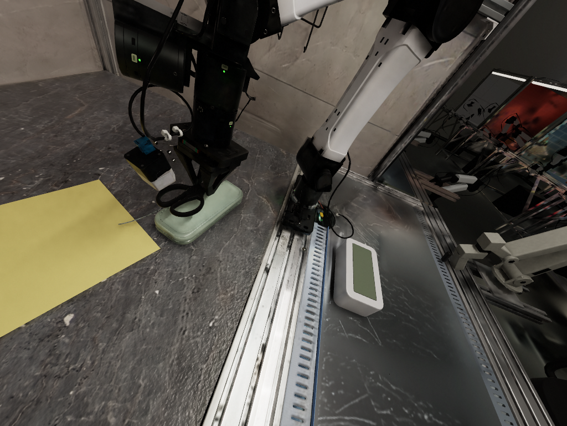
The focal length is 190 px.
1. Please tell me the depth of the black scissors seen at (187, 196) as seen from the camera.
32.3 centimetres
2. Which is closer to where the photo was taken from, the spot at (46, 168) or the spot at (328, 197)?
the spot at (46, 168)
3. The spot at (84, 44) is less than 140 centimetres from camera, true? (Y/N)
Y
